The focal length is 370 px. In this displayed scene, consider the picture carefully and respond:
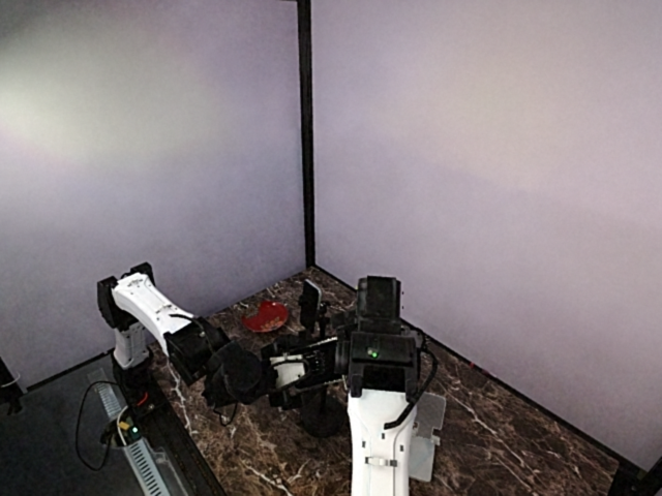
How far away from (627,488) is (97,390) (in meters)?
1.325

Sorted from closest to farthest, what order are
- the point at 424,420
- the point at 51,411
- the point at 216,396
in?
1. the point at 216,396
2. the point at 424,420
3. the point at 51,411

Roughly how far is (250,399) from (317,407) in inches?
18.00

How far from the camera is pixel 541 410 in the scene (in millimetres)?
986

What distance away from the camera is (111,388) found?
1.003 m

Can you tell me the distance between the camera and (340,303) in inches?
52.38

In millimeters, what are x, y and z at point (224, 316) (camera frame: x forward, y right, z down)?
(1264, -364, 236)

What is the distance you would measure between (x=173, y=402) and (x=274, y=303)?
449 mm

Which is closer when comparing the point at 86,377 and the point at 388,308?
the point at 388,308

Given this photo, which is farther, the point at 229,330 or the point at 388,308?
the point at 229,330

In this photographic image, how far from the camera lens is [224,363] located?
509 millimetres

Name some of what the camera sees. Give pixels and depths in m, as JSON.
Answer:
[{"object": "black phone stand", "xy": [324, 422], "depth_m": 0.905}, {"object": "red flowered dish", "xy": [252, 315], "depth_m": 1.261}]

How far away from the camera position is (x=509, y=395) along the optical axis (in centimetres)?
100.1

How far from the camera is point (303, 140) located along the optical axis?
4.318 feet

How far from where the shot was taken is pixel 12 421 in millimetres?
916

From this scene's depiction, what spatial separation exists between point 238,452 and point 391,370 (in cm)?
67.8

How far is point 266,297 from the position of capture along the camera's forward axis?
1.358 m

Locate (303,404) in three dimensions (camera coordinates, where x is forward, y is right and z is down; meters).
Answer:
(0.605, -0.045, 0.258)
